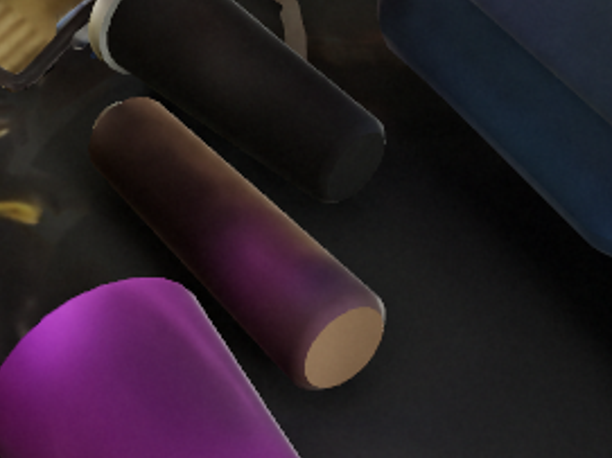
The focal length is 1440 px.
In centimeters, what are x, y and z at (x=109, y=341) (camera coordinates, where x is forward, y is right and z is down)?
(31.1, -4.2, 2.4)

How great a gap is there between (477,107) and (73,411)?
178 millimetres

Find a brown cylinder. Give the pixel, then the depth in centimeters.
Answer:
[197, 190], 39.4 centimeters

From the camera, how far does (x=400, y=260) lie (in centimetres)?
43.2

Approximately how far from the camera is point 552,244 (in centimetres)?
44.6

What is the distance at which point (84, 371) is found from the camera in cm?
30.8

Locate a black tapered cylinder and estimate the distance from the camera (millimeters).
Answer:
(150,3), 461 millimeters

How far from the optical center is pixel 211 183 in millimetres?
395

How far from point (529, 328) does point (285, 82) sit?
0.344 feet

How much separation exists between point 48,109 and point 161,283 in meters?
0.164

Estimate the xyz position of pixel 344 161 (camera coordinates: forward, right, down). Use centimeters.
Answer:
(43.2, 1.2, -2.0)

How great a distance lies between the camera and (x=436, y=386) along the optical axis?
0.390 metres

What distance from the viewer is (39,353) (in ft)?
1.026

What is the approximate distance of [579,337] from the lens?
0.413 metres

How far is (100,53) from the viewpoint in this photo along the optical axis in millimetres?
478
